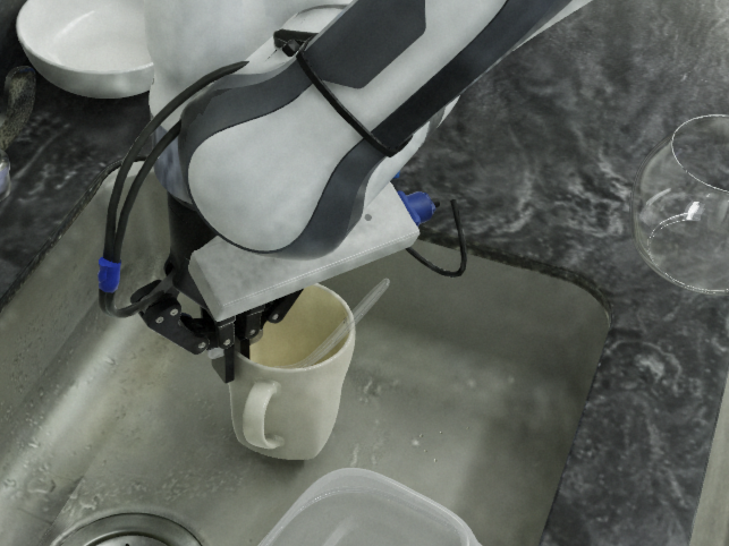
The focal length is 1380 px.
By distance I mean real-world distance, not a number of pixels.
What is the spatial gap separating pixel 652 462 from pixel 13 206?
1.606ft

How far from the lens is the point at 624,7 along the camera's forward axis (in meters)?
1.246

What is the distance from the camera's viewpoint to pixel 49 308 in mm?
1019

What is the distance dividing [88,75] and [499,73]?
342mm

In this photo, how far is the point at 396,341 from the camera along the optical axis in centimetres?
110.2

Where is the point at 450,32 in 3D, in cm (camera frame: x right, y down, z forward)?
(3.6, -10.1, 57.6)

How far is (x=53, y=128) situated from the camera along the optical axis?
1.078 metres

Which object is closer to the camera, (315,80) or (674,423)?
(315,80)

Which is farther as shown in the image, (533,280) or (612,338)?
(533,280)

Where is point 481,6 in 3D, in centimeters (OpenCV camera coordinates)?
(4.8, -11.0, 56.5)

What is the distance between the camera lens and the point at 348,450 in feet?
3.454

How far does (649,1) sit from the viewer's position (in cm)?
125.5

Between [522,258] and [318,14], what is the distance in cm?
35.1

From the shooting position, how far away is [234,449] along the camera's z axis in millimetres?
1049

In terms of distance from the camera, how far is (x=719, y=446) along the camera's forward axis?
6.569ft

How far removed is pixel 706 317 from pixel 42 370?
48.7 cm

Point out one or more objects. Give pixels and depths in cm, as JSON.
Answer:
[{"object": "clear glass vessel", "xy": [703, 187], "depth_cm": 91.9}, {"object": "clear plastic utensil", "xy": [369, 298], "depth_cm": 95.0}, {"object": "faucet handle", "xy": [17, 99], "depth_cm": 95.9}]

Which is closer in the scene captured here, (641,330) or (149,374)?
(641,330)
